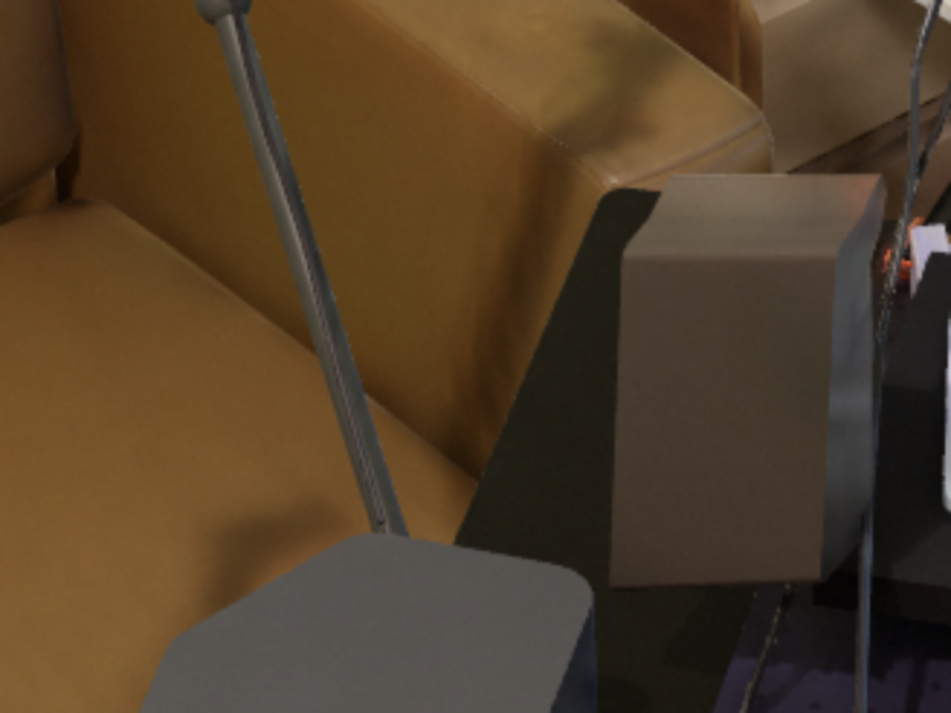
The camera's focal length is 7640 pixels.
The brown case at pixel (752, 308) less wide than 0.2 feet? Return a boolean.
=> false
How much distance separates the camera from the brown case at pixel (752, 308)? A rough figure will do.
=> 11 feet
